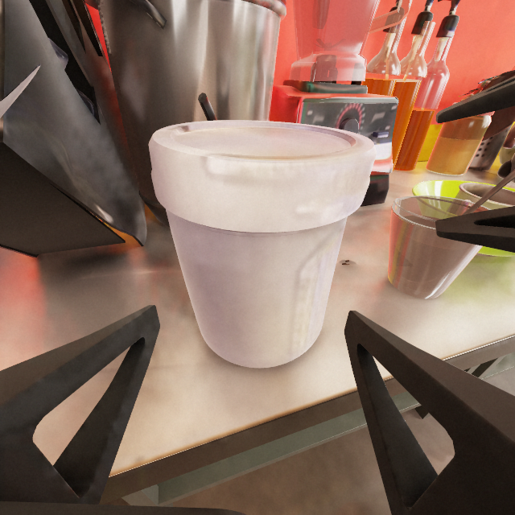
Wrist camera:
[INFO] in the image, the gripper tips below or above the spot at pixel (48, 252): below
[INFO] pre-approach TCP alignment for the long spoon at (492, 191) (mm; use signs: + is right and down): (208, -31)
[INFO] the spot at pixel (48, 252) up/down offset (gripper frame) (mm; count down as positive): 50
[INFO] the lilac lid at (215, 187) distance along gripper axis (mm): 11
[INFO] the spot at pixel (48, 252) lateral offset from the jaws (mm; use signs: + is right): -250
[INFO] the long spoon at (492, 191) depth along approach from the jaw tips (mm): 130
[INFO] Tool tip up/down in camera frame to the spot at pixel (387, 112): up
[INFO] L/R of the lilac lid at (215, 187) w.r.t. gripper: left
